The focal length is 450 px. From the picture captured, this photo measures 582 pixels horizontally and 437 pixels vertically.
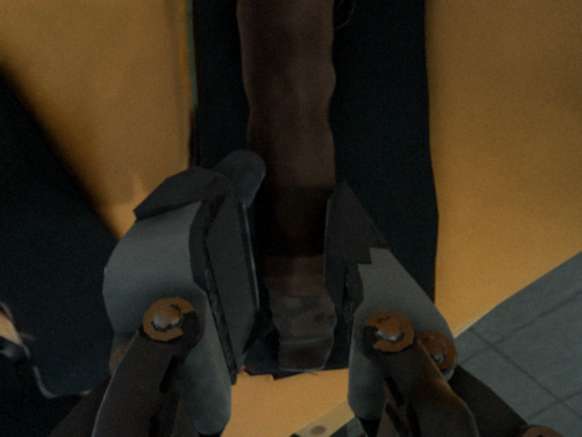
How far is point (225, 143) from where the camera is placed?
158 mm

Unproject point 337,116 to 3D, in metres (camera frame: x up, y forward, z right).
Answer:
(0.034, 0.153, 0.016)

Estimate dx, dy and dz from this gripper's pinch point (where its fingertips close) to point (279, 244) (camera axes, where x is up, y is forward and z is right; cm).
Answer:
(-1.1, 0.0, -0.4)

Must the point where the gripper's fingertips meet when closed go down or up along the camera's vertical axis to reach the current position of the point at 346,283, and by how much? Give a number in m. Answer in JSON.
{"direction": "down", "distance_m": 0.020}

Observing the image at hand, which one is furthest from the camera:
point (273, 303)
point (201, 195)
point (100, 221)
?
point (100, 221)

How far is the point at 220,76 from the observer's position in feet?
0.476

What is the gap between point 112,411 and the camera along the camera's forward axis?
2.64 inches

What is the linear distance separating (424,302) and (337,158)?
7.5 cm

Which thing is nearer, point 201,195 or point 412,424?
point 412,424

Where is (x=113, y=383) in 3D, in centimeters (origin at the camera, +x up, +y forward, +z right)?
(-2.6, 7.1, -2.8)

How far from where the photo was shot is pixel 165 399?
0.072 metres

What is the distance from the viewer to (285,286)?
0.482 feet

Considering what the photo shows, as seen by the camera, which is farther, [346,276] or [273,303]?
[273,303]

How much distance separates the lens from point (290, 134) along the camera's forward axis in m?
0.123

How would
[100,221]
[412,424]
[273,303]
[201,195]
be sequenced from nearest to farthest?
1. [412,424]
2. [201,195]
3. [273,303]
4. [100,221]

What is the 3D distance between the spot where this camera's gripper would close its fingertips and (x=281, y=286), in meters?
0.029

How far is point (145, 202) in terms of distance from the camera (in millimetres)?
87

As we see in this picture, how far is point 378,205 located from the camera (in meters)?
0.172

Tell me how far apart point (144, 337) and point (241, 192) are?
0.037 m

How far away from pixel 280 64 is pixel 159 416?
89 mm

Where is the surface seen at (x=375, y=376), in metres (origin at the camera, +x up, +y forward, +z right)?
(-0.031, 0.089, 0.017)

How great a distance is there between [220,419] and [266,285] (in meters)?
0.050

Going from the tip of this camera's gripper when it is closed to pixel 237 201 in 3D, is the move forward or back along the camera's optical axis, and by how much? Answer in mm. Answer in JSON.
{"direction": "back", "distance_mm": 31}

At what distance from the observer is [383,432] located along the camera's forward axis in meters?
0.083

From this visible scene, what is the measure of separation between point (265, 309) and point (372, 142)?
3.51 inches

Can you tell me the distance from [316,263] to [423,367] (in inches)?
2.55

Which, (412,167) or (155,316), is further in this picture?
(412,167)
